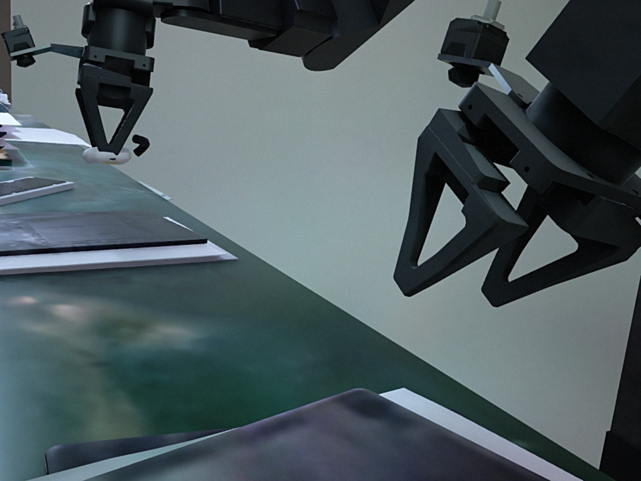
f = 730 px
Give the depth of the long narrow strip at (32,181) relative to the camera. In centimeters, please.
103.0 centimeters
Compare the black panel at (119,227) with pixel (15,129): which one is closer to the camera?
the black panel at (119,227)
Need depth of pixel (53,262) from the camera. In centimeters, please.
64.4 centimeters
